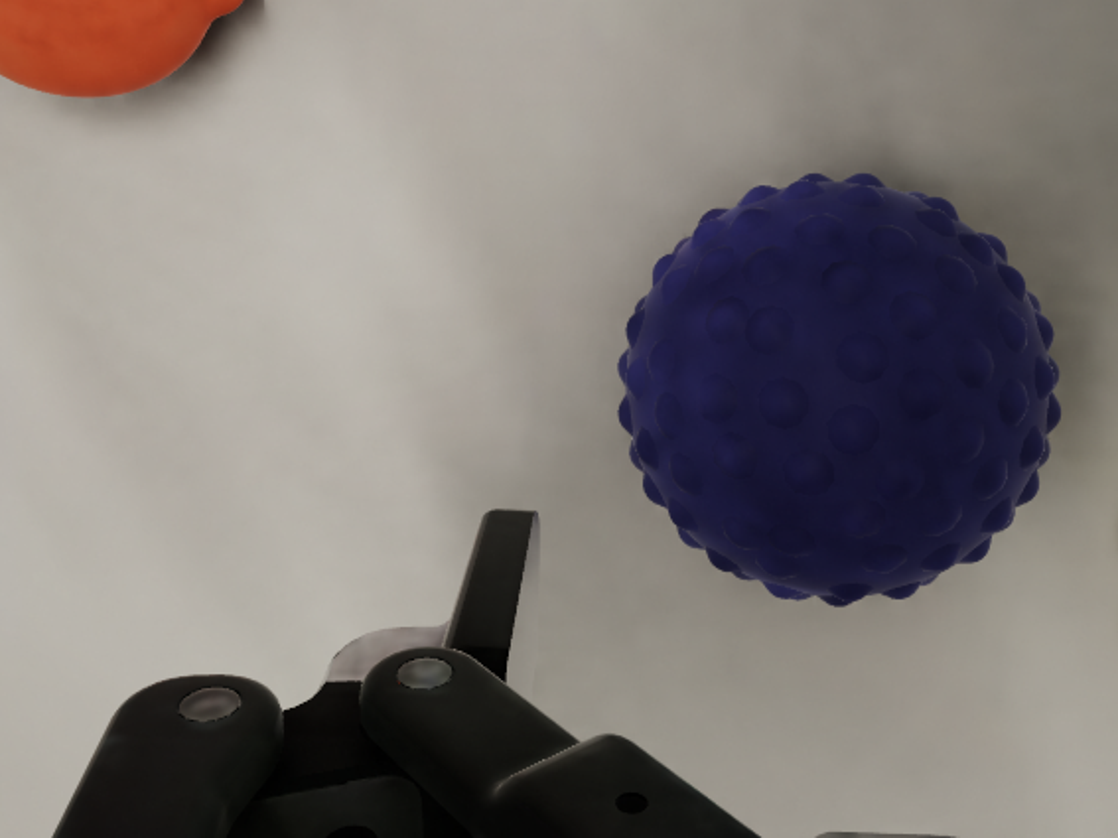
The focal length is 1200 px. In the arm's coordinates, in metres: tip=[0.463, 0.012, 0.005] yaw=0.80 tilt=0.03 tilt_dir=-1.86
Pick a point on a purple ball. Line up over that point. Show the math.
Purple ball: at (896, 334)
Going straight down, the gripper lands at: (814, 450)
Offset right in the picture ≈ 0.012 m
Offset up in the picture ≈ 0.020 m
Picture right, in the arm's axes = (cos(yaw), sin(yaw)) = (cos(0.80), sin(0.80)) = (0.697, 0.717)
Picture up, in the arm's axes = (-sin(yaw), cos(yaw)) = (-0.717, 0.697)
Move = offset right × picture right + offset up × picture up = 0.012 × (0.697, 0.717) + 0.020 × (-0.717, 0.697) = (-0.006, 0.023) m
Target = tip + move = (0.463, 0.012) + (-0.006, 0.023) = (0.457, 0.035) m
Length of the move = √((-0.006)² + 0.023²) = 0.024 m
Lined up already (within 0.02 m)? 0.024 ≥ 0.02, so no
